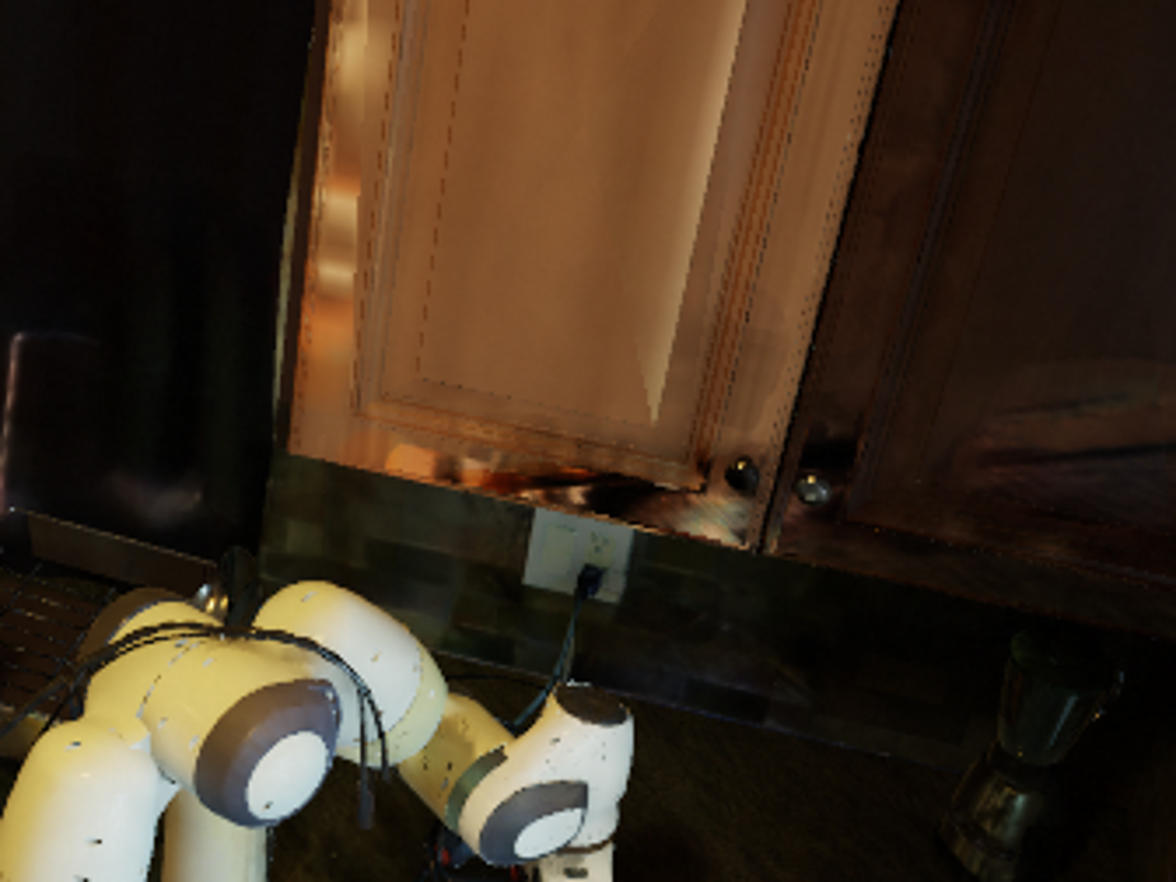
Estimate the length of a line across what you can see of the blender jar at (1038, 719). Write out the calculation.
Actual span ≈ 17.3 cm
Opposite edges: (1008, 781), (1081, 635)
Span in pixels = √((1081 - 1008)² + (781 - 635)²) = 163 px
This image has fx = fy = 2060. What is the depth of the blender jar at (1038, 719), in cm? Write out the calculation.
Distance from the camera = focal length · actual span / span in pixels = 2060 · 17.3 / 163 = 218.6 cm
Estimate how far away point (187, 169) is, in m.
2.17
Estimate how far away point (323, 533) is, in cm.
242.9
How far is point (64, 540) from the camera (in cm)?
243.1
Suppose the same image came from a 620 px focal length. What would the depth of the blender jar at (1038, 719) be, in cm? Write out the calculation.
Distance from the camera = focal length · actual span / span in pixels = 620 · 17.3 / 163 = 65.8 cm
